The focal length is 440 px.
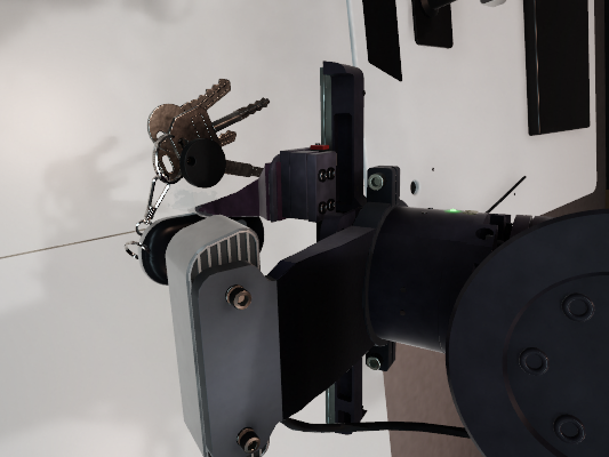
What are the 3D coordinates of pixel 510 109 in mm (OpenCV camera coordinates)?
(345, -200, 726)

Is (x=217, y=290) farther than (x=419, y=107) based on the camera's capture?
No

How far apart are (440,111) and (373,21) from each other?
16.4 cm

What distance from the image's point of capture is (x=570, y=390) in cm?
8.2

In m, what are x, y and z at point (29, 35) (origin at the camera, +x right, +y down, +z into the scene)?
(-0.171, -0.120, 0.279)

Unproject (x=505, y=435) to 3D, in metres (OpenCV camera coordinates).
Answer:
(0.040, 0.042, 0.087)

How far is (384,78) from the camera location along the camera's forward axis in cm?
52.0

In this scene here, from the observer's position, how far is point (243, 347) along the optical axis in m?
0.123

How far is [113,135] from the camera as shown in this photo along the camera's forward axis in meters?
0.315

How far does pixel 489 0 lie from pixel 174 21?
1.105 ft

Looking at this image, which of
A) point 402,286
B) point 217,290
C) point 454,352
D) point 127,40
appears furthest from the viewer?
point 127,40

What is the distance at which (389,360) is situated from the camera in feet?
0.636

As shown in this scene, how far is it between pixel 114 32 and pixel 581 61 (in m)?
0.902

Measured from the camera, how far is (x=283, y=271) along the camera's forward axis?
12.7cm

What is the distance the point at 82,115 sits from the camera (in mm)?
301

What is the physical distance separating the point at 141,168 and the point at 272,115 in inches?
5.31

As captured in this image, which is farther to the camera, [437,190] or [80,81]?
[437,190]

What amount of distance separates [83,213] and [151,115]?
0.124 m

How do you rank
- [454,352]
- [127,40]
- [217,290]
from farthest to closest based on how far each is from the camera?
[127,40], [217,290], [454,352]

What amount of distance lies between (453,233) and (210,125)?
142mm

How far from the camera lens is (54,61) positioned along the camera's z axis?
289mm

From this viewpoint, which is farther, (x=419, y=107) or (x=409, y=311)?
(x=419, y=107)

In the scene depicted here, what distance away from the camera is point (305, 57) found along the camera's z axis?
0.433 metres
